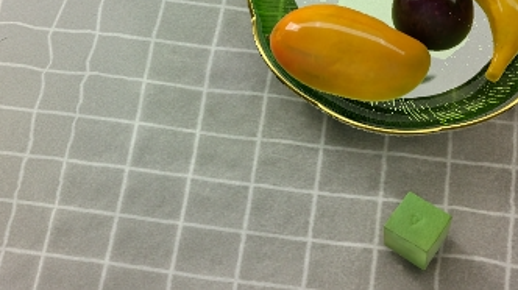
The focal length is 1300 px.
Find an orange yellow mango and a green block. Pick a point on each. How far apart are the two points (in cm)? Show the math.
Orange yellow mango: pixel (301, 42), depth ≈ 95.5 cm
Green block: pixel (418, 242), depth ≈ 89.8 cm
Gap in the image plane ≈ 16.0 cm
Depth gap = 95.5 − 89.8 = 5.7 cm
Straight-line distance = √(gap in the image plane² + depth gap²) = √(16.0² + 5.7²) = 17.0 cm
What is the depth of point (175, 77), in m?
1.018
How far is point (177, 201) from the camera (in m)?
0.961
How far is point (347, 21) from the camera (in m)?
0.961
